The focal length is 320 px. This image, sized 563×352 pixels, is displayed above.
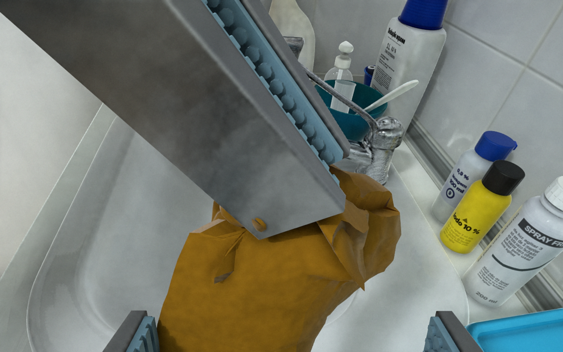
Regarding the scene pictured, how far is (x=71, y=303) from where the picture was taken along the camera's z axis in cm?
30.5

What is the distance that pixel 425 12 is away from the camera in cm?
48.0

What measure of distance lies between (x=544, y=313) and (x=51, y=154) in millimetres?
1000

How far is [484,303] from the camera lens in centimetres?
36.5

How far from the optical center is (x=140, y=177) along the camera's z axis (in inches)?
20.22

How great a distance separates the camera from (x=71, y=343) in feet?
0.916

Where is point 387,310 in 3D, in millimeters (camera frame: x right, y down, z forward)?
(111, 140, 333)

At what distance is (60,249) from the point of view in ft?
1.140

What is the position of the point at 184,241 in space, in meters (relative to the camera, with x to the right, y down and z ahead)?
(-0.154, 0.104, 0.510)

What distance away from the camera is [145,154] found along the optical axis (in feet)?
1.813

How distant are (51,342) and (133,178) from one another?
0.259m

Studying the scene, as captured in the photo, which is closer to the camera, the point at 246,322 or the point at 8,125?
the point at 246,322

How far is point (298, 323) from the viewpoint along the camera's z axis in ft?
0.313

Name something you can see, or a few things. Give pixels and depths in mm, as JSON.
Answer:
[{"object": "white mixing spatula", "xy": [412, 83], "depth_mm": 408}, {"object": "white bottle", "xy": [507, 269], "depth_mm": 327}, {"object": "chrome tap", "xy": [380, 131], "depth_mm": 428}, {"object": "clear pump bottle", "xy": [340, 68], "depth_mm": 560}, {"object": "yellow bottle", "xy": [478, 199], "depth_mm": 371}]

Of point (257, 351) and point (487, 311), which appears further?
point (487, 311)

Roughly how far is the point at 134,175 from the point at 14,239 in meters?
0.827

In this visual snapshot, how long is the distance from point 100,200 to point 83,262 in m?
0.092
